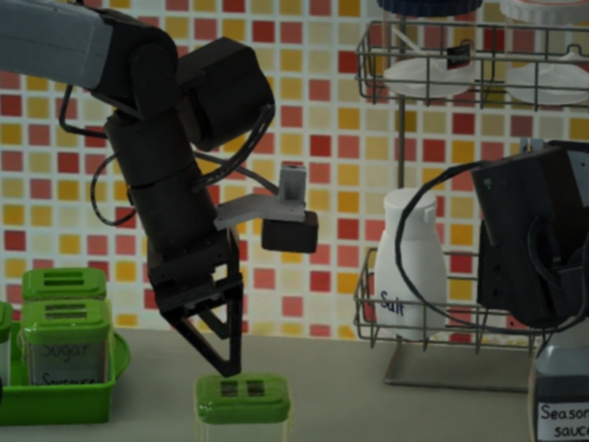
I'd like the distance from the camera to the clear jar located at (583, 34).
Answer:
approx. 2.60m
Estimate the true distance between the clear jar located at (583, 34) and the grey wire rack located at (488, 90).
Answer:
approx. 0.10m
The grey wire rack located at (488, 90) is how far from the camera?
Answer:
approx. 2.66m
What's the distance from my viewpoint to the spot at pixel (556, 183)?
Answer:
approx. 2.33m
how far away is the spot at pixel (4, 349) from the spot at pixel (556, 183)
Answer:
approx. 0.53m
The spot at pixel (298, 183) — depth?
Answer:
approx. 2.45m
